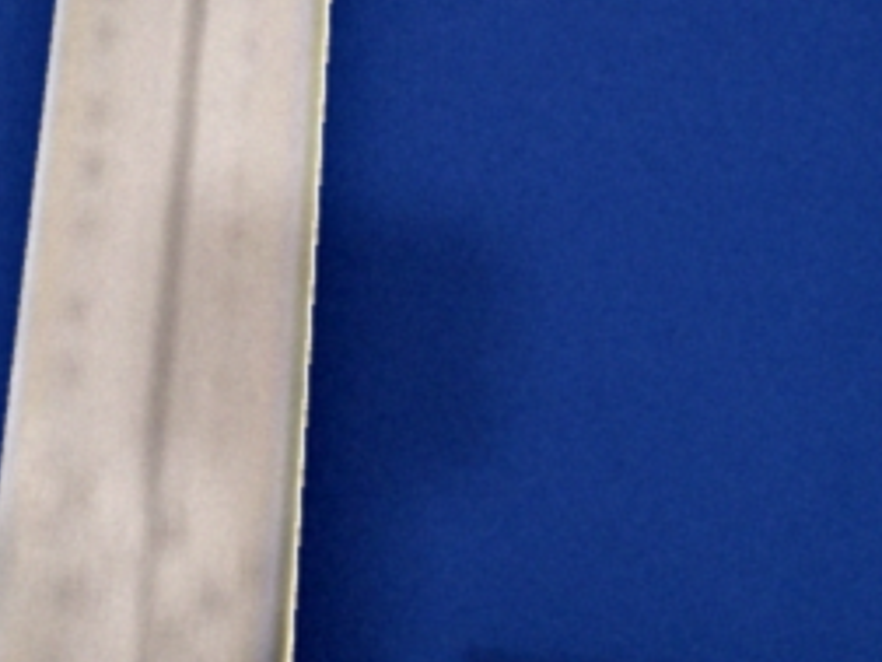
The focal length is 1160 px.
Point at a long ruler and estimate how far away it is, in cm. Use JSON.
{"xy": [155, 176], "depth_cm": 15.3}
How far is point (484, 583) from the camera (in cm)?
14.9
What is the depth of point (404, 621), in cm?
14.8
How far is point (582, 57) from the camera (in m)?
0.167
